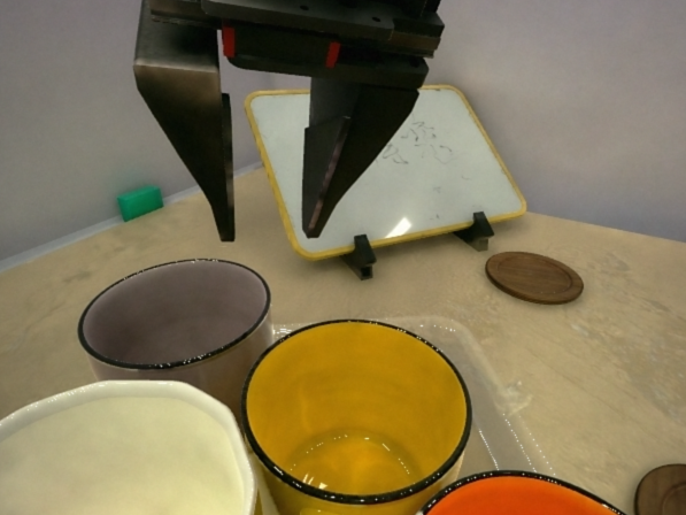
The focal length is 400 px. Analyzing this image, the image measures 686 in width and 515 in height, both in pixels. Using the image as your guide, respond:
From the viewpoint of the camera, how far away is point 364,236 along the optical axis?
0.39 metres

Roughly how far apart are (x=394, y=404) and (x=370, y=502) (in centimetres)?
9.2

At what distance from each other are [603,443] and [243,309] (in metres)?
0.23

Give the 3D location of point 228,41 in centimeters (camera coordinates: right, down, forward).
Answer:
(-3.0, -5.6, 10.6)

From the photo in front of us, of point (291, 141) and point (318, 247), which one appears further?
point (291, 141)

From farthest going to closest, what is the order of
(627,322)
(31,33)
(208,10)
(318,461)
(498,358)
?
1. (31,33)
2. (627,322)
3. (498,358)
4. (318,461)
5. (208,10)

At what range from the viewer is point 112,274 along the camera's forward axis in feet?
1.28

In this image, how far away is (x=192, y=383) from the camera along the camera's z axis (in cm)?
17.5

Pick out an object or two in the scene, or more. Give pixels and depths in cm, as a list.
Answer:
- small green block (141, 199): 50.6 cm
- whiteboard stand (363, 261): 37.5 cm

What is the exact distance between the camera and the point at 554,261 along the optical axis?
1.364 ft

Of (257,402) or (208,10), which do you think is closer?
(208,10)

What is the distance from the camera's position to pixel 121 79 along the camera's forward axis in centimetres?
46.8

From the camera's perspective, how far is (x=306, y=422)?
214mm

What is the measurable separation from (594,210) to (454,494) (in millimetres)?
541

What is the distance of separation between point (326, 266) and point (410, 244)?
0.11 meters

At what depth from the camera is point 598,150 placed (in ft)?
1.69

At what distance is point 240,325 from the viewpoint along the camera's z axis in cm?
25.8

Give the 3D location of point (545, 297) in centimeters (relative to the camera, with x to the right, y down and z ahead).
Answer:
(18.2, 3.6, 35.9)
